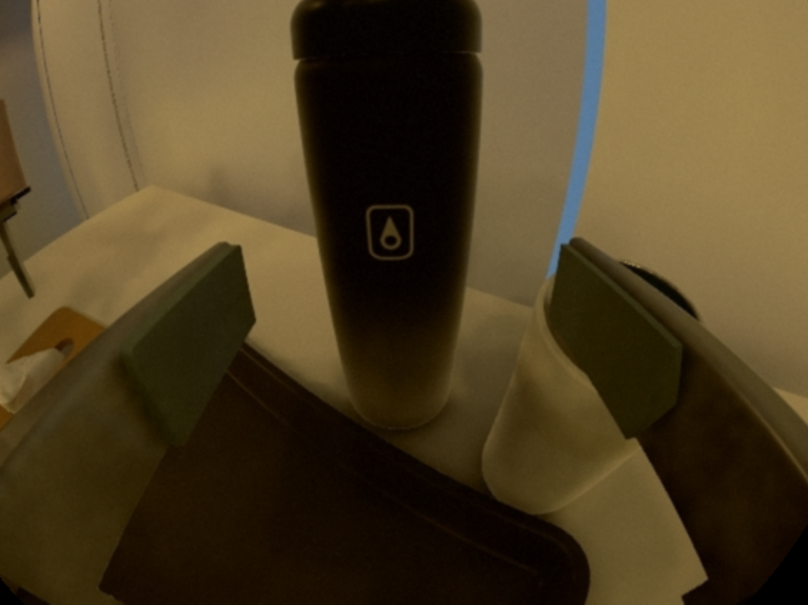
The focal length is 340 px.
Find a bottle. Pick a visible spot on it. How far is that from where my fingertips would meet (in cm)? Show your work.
Where the fingertips would meet: pixel (401, 283), depth ≈ 8.0 cm
Bottle: pixel (388, 325), depth ≈ 14.8 cm
Forward = object depth − fingertip depth = 14.8 − 8.0 = 6.8 cm
Right of the fingertips ≈ -0.2 cm
Down from the fingertips ≈ 2.3 cm
Straight-line distance = √(forward² + right² + down²) = √(6.8² + (-0.2)² + 2.3²) = 7.2 cm
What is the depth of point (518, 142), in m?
0.323
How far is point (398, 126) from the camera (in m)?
0.099
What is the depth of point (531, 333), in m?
0.114
